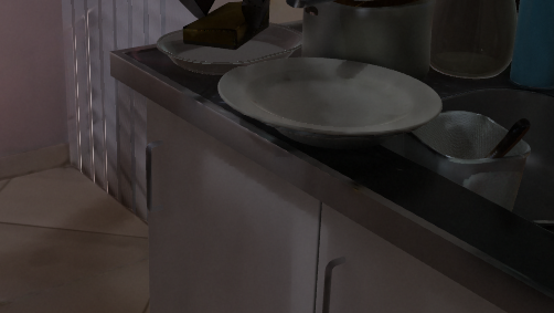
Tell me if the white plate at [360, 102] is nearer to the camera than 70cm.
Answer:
no
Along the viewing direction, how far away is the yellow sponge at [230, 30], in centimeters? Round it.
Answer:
129
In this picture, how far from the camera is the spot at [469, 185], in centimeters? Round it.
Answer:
106
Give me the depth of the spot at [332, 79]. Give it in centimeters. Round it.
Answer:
120
